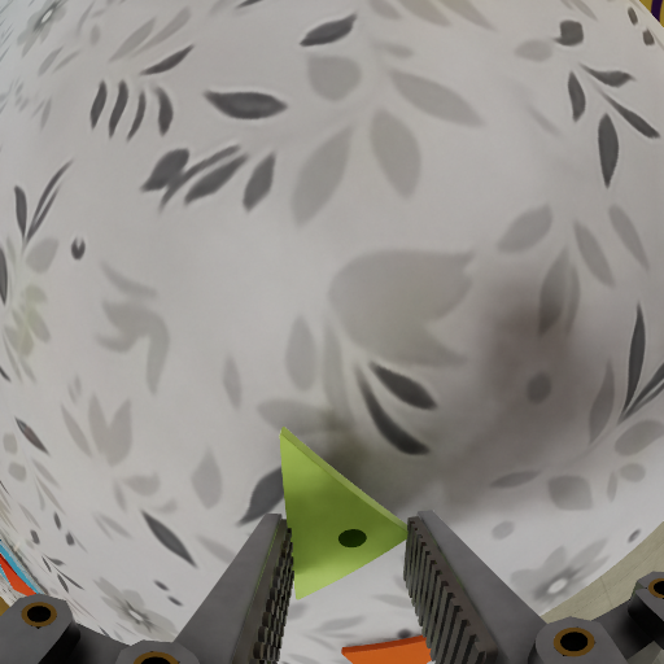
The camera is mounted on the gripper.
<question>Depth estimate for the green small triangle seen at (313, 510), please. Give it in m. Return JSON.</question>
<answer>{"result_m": 0.075}</answer>
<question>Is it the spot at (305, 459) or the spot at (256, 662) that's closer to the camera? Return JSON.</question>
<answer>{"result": "spot at (256, 662)"}</answer>
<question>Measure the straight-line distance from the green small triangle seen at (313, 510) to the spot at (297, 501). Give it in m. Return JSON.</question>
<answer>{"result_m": 0.005}</answer>
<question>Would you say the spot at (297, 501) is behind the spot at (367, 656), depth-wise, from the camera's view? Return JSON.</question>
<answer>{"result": false}</answer>
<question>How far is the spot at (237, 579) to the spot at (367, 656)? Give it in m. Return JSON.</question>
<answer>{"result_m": 0.142}</answer>
